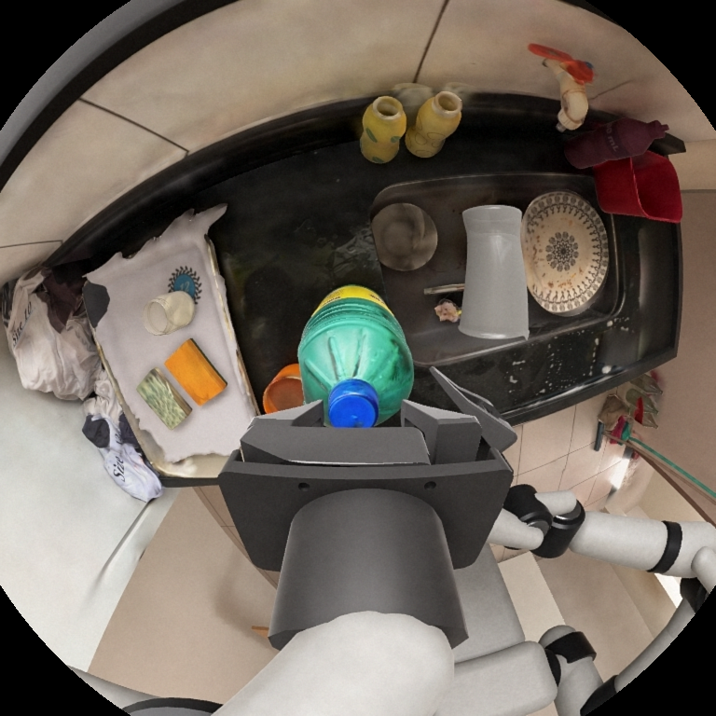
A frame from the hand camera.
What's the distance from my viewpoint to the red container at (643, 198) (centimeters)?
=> It's roughly 34.6 centimeters from the lens.
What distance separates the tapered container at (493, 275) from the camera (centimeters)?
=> The depth is 45.2 centimeters.
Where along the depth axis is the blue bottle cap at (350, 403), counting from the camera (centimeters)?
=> 18.0 centimeters, roughly.
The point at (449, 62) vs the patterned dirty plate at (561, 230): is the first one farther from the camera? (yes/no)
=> No.
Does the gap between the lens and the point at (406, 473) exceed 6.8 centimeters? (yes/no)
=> Yes.
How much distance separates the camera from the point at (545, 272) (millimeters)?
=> Roughly 504 millimeters from the viewpoint.
